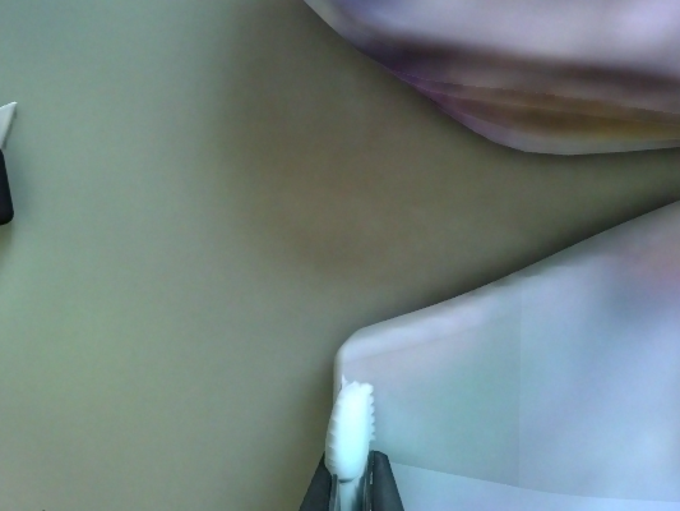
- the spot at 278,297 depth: 130 mm
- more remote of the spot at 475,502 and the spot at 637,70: the spot at 475,502
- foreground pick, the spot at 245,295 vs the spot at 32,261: the spot at 245,295
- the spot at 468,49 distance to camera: 67 mm
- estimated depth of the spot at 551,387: 87 mm
